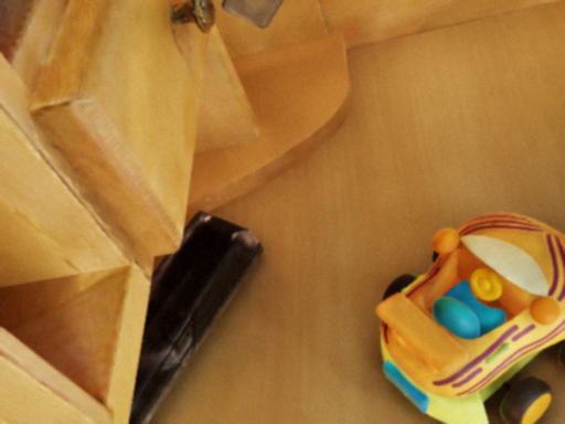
Q1. How far into the scene is the desk drawer near (x=125, y=120), counting from the camera?
A1. 22.1 centimetres

Q2. What's the camera depth reading for point (x=149, y=110)?
A2. 24.3 centimetres

Q3. Which object has the greater depth, point (x=172, y=319) or point (x=416, y=298)?
A3. point (x=172, y=319)

Q4. Compute the depth of the orange striped toy car near (x=458, y=320) in camera coordinates.
A4. 30.7 centimetres

Q5. point (x=117, y=117) further from lens than point (x=424, y=343)
Return a boolean.
A5. false

Q6. Depth reading at point (x=432, y=360)?
A6. 29.2 centimetres

Q7. How far into the scene is point (x=432, y=388), counting from the camera?
A7. 30.9 centimetres

